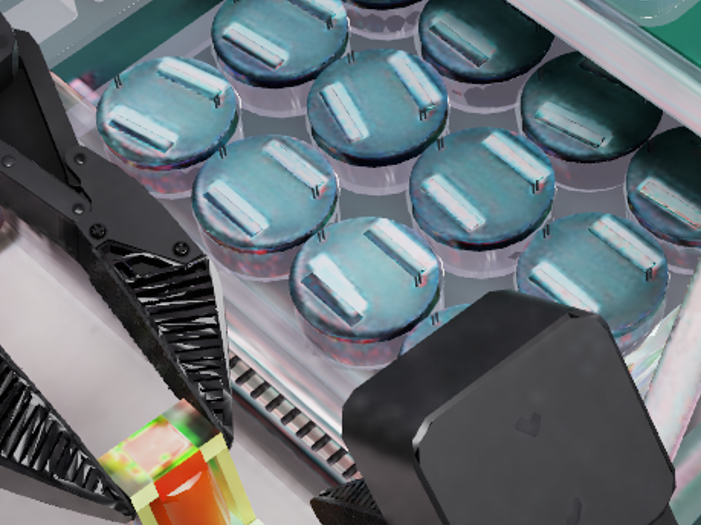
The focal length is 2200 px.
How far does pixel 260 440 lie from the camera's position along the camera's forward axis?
1005 millimetres

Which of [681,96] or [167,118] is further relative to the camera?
[167,118]

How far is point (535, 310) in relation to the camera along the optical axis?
1.314 ft

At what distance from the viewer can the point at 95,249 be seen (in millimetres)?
636

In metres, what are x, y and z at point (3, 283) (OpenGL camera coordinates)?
(-0.171, -0.010, -1.089)

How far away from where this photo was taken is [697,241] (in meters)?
0.895

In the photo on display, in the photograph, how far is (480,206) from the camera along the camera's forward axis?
910mm

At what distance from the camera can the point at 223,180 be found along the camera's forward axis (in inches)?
36.66

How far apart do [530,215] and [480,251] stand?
2.5cm

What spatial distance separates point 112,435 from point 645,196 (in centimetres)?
28.5

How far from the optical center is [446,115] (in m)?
0.953

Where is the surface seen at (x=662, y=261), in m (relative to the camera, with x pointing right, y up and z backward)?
(0.126, 0.000, -0.885)

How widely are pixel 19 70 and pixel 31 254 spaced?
438mm

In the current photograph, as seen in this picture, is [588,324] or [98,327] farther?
[98,327]

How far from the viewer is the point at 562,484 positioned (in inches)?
15.66

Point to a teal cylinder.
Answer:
[352, 92]

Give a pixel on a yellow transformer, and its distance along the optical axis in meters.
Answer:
[168,486], 0.619 meters

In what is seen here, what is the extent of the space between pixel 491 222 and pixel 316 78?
4.40 inches

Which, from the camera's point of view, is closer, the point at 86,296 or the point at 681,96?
the point at 681,96
